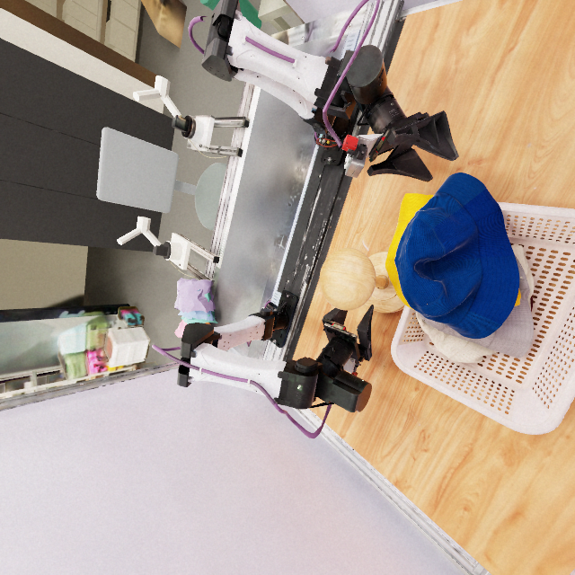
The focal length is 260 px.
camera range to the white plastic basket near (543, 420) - 417 mm
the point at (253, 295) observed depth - 1036 mm
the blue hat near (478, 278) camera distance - 441 mm
